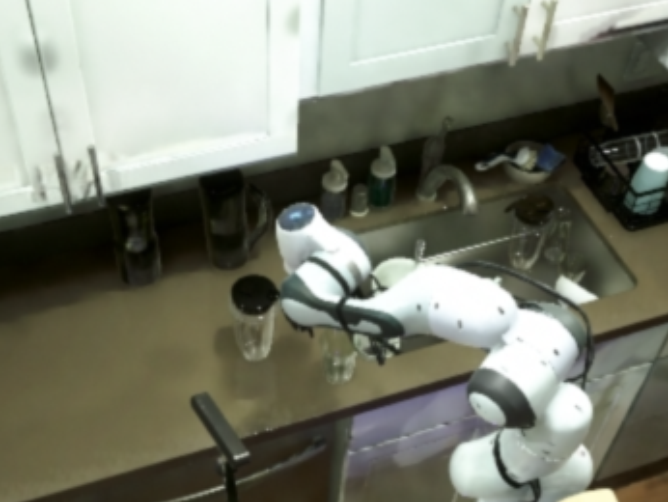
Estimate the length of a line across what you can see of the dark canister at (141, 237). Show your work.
Real span ≈ 9.4 cm
Opposite edges: (114, 242), (156, 235)
Span in pixels = sqrt((156 - 114)^2 + (242 - 235)^2) = 43 px
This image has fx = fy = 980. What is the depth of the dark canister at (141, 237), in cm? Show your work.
Distance from the camera = focal length * real span / span in pixels = 980 * 9.4 / 43 = 214.2 cm
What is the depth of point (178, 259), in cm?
233.3
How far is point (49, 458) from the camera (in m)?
1.986
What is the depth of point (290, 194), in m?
2.454
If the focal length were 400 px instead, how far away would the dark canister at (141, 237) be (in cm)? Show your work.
Distance from the camera = focal length * real span / span in pixels = 400 * 9.4 / 43 = 87.4 cm
